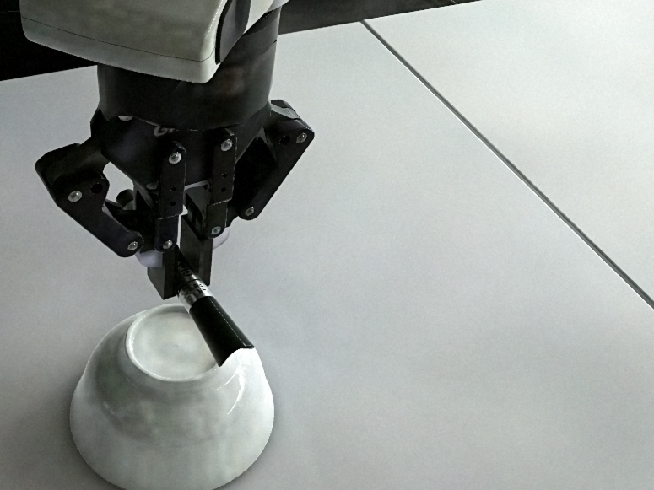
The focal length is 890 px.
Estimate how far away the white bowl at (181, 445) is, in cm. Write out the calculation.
True size ~ 11.5 cm
Edge pixels: (89, 358), (256, 459)
Size in the image = sqrt((256 - 89)**2 + (459 - 358)**2) = 195 px
Distance from the camera = focal length * true size / size in the image = 890 * 11.5 / 195 = 52.5 cm
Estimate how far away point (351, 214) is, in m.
0.72
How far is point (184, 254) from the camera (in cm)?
47.7
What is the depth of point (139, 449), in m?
0.50
